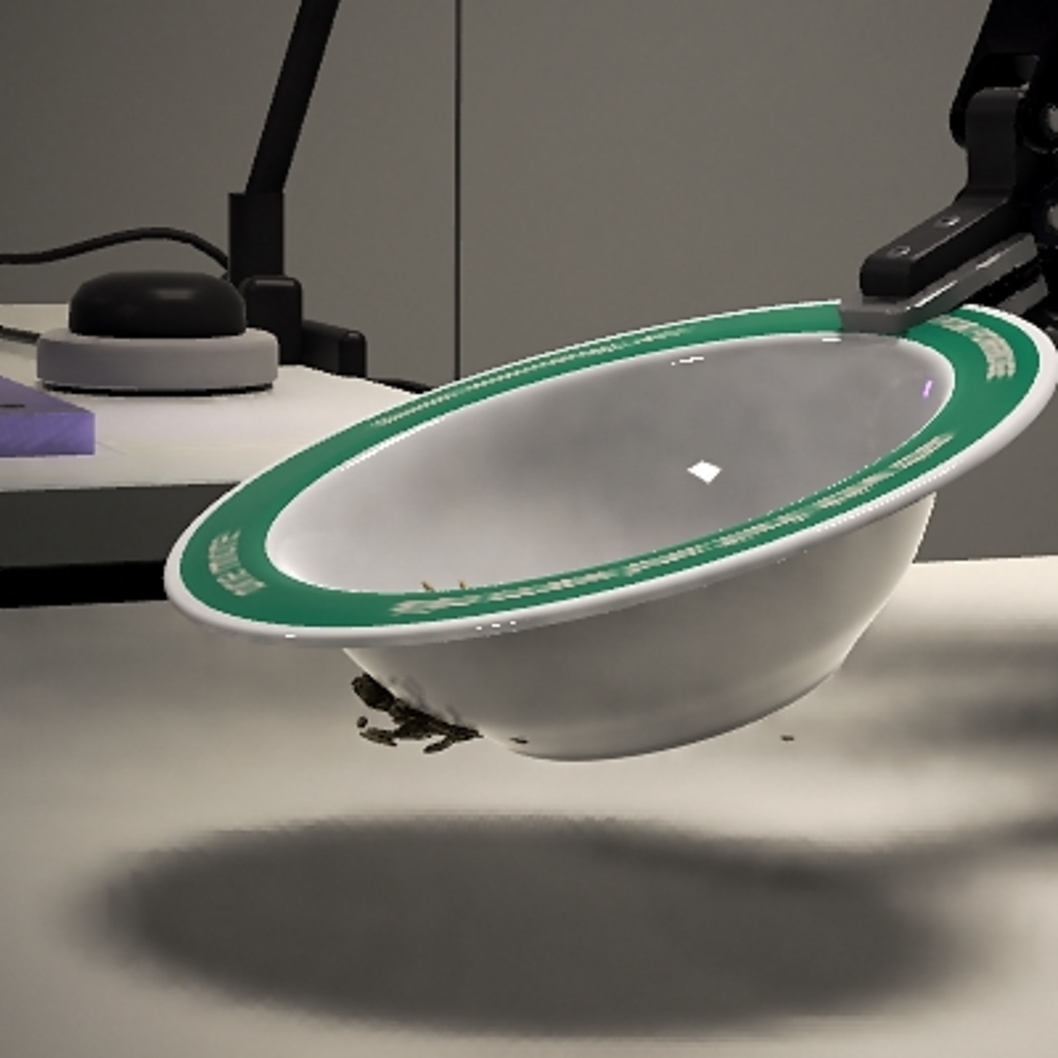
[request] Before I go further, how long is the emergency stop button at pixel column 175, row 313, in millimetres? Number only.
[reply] 90
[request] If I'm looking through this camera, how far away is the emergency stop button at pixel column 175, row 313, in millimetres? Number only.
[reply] 1338
